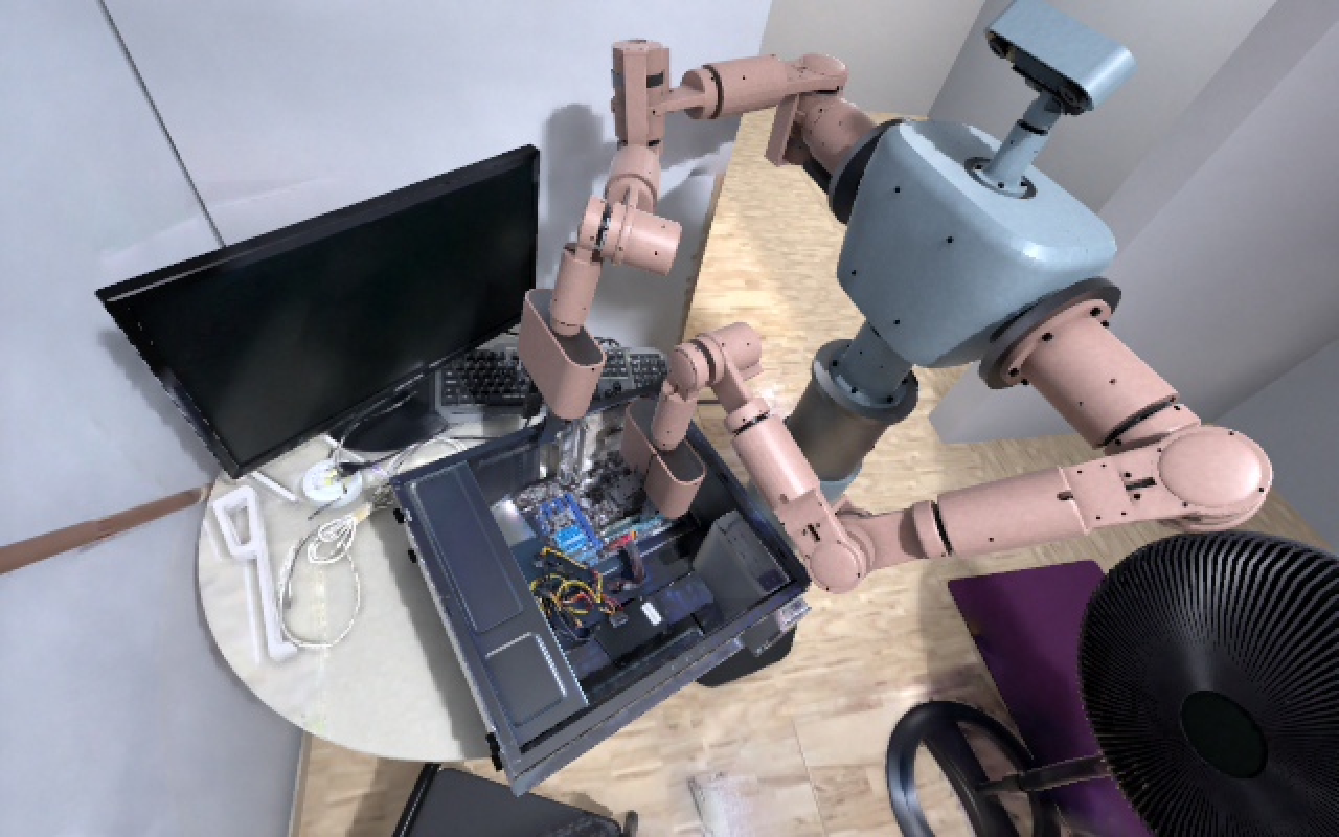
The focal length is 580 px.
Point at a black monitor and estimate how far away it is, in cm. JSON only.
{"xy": [283, 327], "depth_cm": 73.8}
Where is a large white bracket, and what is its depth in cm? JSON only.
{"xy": [243, 501], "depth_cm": 87.9}
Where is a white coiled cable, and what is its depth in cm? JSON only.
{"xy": [352, 519], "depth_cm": 88.1}
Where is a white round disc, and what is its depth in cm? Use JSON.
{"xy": [325, 488], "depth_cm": 89.9}
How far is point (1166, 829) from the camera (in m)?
0.90
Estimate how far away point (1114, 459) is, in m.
0.57
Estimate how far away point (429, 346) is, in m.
0.97
